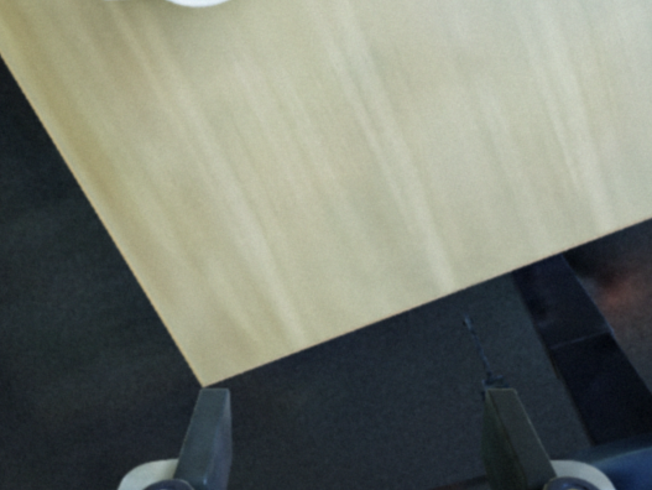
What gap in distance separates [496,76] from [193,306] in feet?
1.06

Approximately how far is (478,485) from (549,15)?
14.84 inches

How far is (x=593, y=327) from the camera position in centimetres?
80.5

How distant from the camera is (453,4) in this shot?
48.3 centimetres

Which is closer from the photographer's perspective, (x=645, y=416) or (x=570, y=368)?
(x=645, y=416)

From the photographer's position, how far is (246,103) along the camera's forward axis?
0.52 metres

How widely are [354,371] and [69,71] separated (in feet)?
3.48

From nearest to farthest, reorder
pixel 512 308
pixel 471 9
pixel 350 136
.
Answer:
1. pixel 471 9
2. pixel 350 136
3. pixel 512 308

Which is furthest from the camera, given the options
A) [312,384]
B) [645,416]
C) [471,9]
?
[312,384]

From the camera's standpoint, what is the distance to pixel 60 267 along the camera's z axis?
1419 mm

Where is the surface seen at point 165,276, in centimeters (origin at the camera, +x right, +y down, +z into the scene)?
(-14.2, 2.8, 58.3)

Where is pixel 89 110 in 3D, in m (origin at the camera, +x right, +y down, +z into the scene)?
(-0.192, -0.109, 0.533)

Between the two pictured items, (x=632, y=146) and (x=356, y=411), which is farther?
(x=356, y=411)

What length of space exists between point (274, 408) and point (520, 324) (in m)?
0.58

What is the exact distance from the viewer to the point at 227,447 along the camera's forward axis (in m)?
0.17

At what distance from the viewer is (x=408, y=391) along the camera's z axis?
1467 mm

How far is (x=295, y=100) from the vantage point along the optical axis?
0.52 metres

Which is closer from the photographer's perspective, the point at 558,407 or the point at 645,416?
the point at 645,416

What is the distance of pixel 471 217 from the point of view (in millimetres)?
542

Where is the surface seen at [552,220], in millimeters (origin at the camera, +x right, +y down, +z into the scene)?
(185, -20, 538)

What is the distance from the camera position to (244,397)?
1506 millimetres

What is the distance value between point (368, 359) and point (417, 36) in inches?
40.75

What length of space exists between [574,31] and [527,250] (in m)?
0.17
